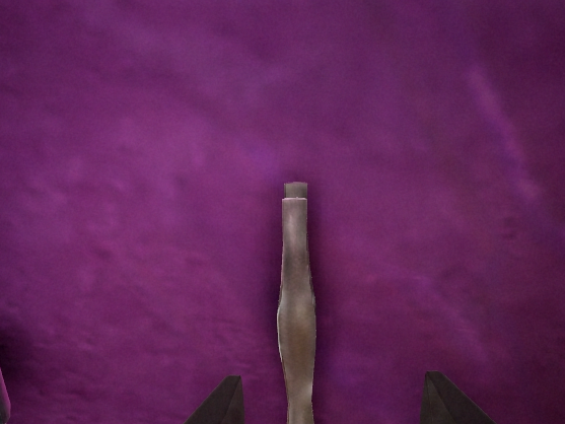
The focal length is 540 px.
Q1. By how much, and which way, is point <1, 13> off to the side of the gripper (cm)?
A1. left: 6.3

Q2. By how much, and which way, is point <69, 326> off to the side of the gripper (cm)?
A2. left: 6.5

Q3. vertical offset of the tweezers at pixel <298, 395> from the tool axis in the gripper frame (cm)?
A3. down: 1.8

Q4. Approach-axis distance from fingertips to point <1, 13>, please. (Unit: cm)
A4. 2.4

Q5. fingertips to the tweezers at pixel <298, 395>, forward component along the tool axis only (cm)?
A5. 1.9

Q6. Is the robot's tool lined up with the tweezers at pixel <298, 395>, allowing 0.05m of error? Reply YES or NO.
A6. YES

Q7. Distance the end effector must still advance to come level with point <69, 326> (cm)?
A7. 2.3

